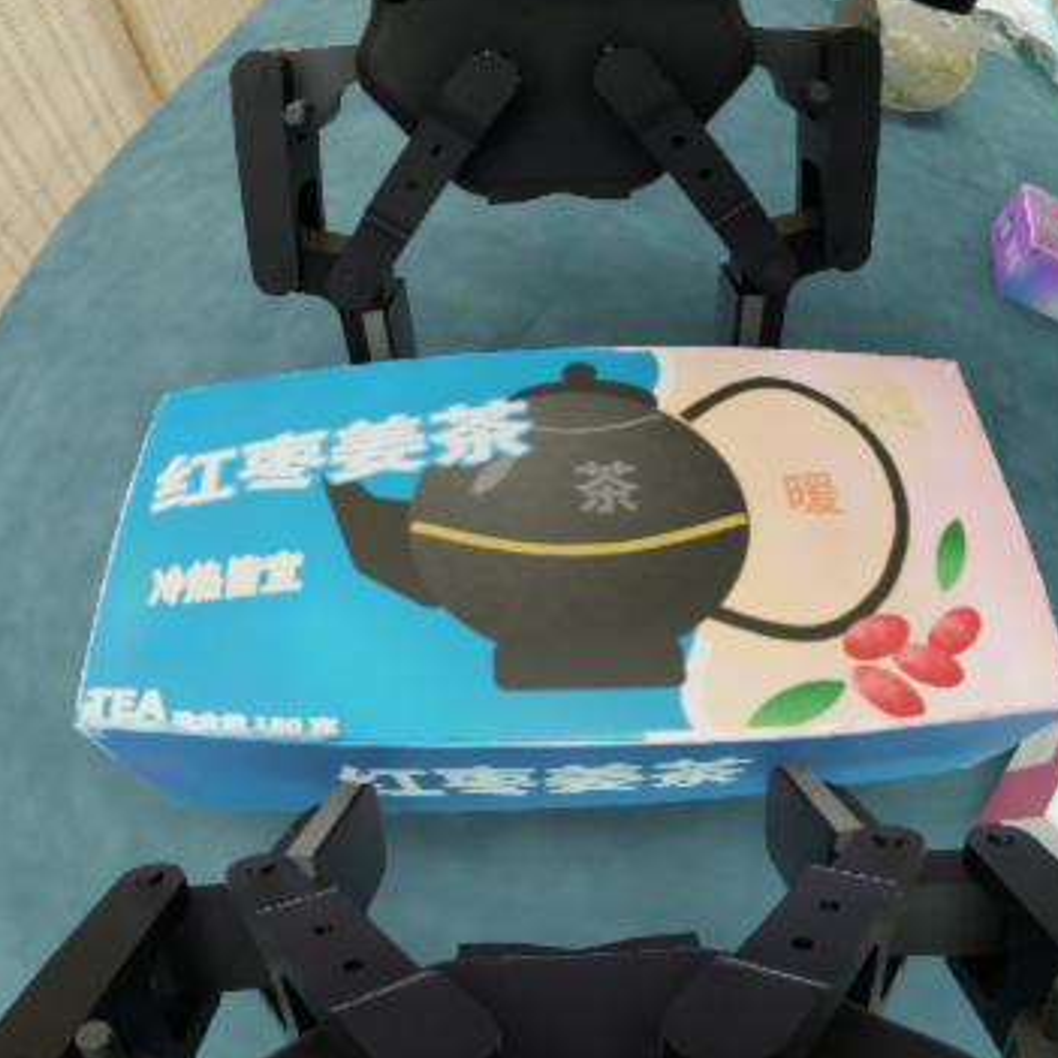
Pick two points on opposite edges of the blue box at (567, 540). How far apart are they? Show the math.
Physical size ≈ 10.3 cm
Endpoints: (559, 349), (580, 807)
Size in the image = √((580 − 559)² + (807 − 349)²) = 458 px
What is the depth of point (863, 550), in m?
0.138
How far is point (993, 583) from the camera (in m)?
0.137
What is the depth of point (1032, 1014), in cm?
6.5
